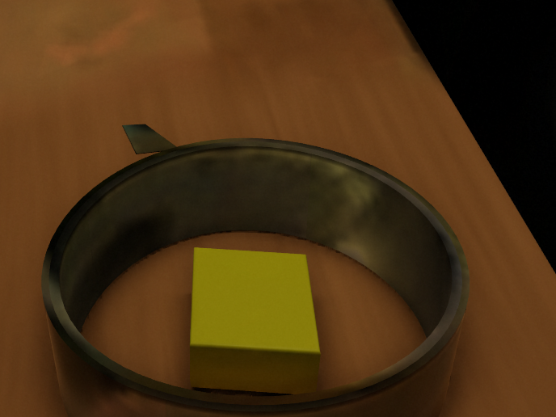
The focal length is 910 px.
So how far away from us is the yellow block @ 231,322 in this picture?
Looks like 18.7cm.
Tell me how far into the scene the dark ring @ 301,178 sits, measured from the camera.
It's roughly 22.1cm from the lens.
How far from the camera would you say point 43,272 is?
Roughly 18.0cm from the viewpoint.
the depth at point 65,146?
Close to 25.7cm.
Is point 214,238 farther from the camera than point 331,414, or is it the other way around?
The farther one is point 214,238.
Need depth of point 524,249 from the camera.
Roughly 23.2cm.
